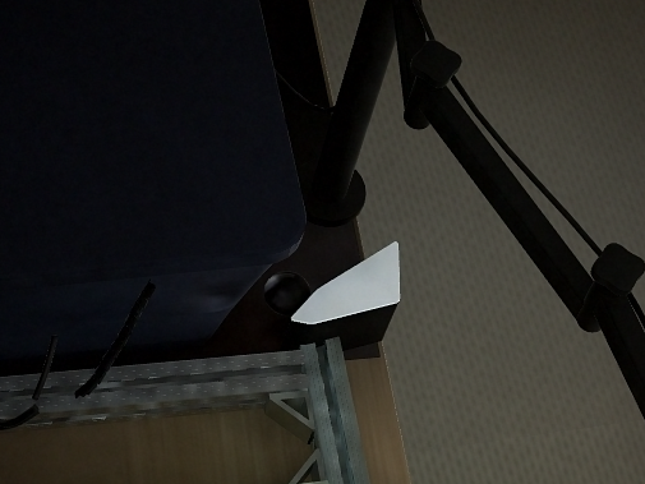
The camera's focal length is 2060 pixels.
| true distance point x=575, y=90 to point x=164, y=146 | 4.6 ft |
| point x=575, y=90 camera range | 9.9 ft |
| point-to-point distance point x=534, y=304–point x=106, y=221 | 4.1 ft |
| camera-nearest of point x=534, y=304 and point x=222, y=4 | Point x=222, y=4 |
